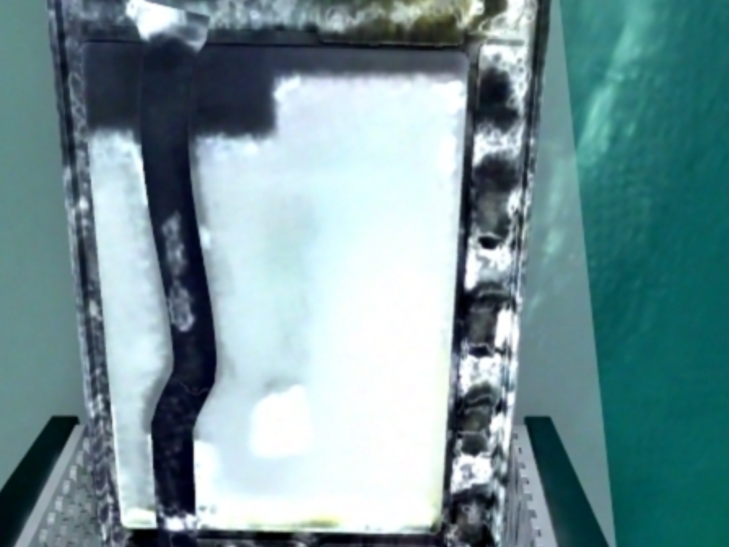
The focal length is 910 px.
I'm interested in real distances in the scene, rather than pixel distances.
[request] What is the Euclidean distance between the spot at pixel (116,365) and the spot at pixel (502,381)?
[reply] About 7 cm.
[request] What is the Euclidean distance between the spot at pixel (137,220) and the spot at pixel (363,440)?
[reply] About 5 cm.
[request] What is the Euclidean distance between the spot at pixel (676,88) and the spot at pixel (428,531)?
[reply] About 9 cm.
[request] How far does the camera sit from the spot at pixel (116,365)?
[reply] About 16 cm.
[request] The spot at pixel (467,409): more than 6.9 cm from the lens or not? Return a boolean.
[reply] True
[request] How far off is the spot at pixel (137,220) from whoever took this picture?
[reply] About 15 cm.
[request] If I'm looking through this camera, how far away is the spot at pixel (502,381)?
[reply] About 16 cm.
